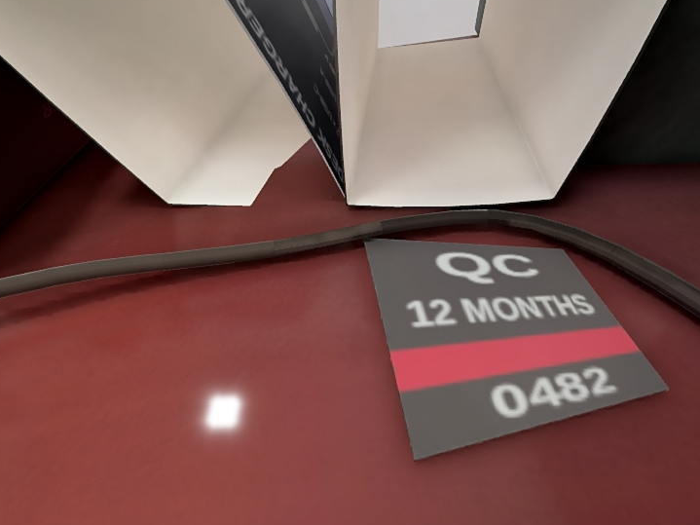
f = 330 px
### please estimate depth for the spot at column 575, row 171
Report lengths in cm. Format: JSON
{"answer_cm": 13.1}

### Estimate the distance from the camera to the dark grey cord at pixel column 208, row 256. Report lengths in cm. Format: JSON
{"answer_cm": 10.5}

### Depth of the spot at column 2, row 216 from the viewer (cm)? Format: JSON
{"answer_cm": 13.4}

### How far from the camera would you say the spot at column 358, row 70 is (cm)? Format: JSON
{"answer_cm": 13.4}

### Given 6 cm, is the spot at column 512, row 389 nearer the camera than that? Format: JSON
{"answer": false}

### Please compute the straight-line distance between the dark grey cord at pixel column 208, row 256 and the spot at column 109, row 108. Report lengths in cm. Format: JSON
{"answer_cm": 7.4}

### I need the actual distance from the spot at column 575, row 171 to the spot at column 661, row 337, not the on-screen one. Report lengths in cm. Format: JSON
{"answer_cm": 7.2}

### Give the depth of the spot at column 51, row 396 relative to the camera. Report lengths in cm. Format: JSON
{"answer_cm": 8.7}

